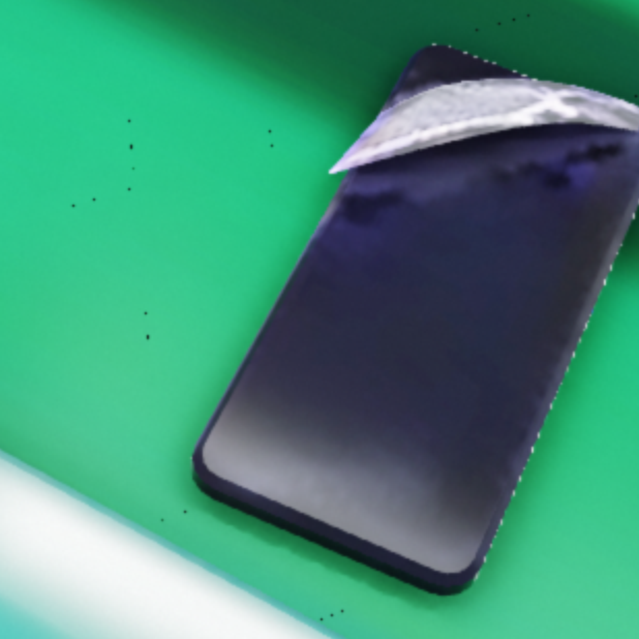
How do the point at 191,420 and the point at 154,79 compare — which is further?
the point at 154,79

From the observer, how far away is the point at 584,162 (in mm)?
635

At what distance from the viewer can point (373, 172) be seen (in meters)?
0.62

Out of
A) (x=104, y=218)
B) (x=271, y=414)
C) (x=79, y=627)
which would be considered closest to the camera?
(x=79, y=627)

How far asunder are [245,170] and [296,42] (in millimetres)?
55

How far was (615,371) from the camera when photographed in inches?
23.79

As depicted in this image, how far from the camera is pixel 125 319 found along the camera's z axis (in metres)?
0.59

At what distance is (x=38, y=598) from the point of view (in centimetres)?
52.6

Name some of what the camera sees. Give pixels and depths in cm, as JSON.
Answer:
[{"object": "black rectangular slab", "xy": [433, 298], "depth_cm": 59.9}]

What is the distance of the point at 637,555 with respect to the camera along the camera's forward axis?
57.0cm

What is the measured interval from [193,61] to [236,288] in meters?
0.09

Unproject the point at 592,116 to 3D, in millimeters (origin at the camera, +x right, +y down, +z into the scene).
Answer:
(81, -60, 641)

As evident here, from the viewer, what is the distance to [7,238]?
0.60m

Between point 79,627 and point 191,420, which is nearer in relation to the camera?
point 79,627

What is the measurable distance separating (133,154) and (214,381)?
82 millimetres

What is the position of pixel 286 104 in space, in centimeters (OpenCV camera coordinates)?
(-1.0, -6.4, 64.7)

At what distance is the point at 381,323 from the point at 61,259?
3.60 inches

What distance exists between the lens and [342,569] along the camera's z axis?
1.827ft
